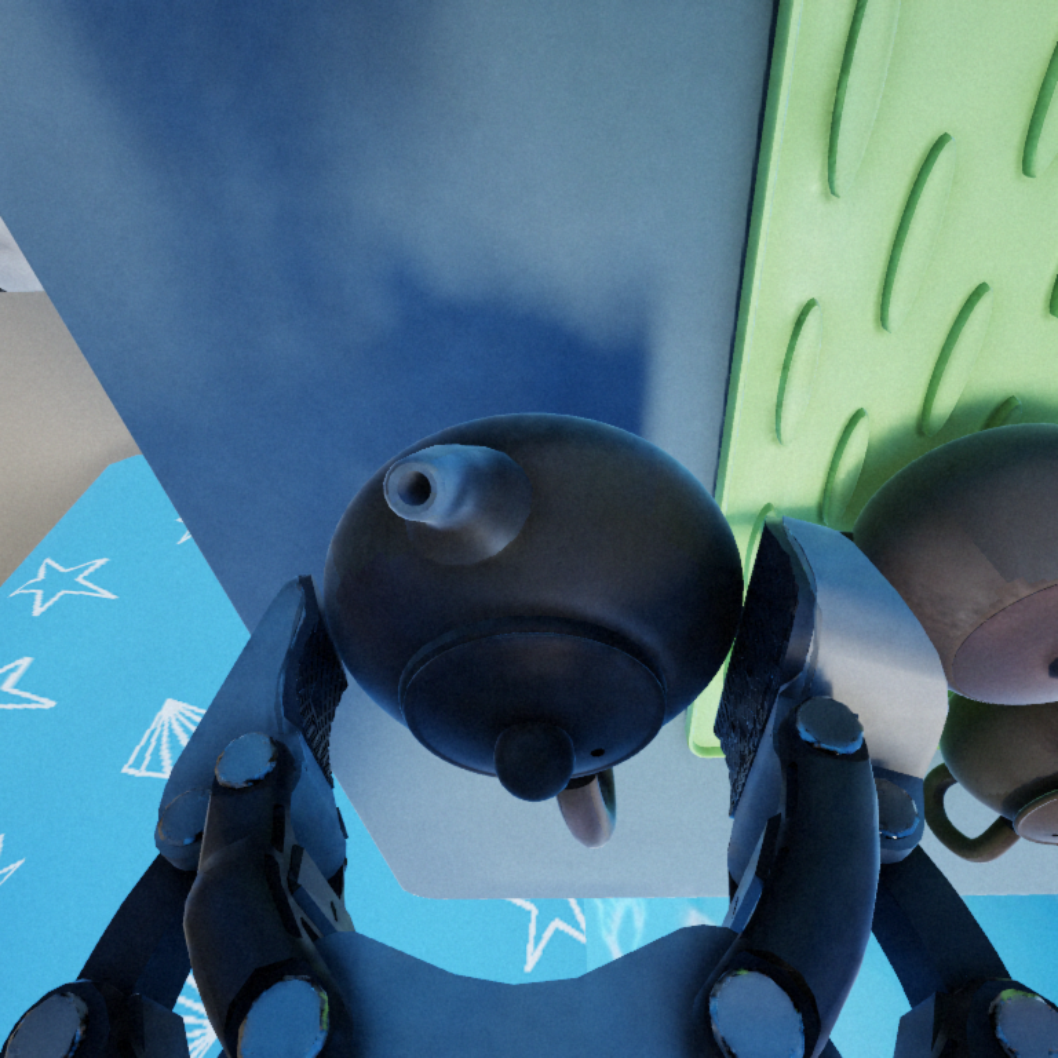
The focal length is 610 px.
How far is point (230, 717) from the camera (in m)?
0.096
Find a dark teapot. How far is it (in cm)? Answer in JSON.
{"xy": [605, 536], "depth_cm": 9.3}
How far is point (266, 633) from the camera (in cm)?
10.8
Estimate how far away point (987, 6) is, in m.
0.115
